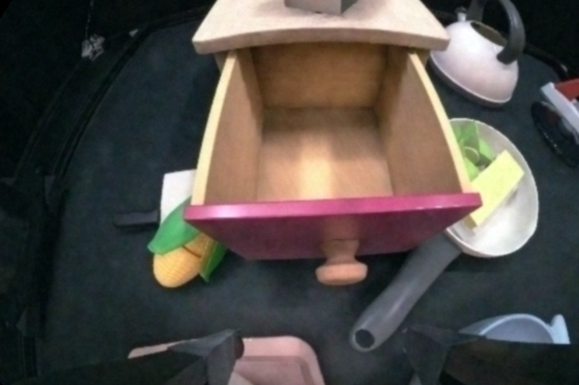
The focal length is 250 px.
> What distance lies between the white kettle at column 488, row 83 and the tips of the gripper? No need to be exact.
approx. 11 inches
> What distance lies between the wooden box at column 294, row 158 and the tips of the gripper? No need to be exact.
approx. 5 inches
> What distance lies between the black disc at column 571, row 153 and the tips of the gripper? No need to be exact.
approx. 15 inches
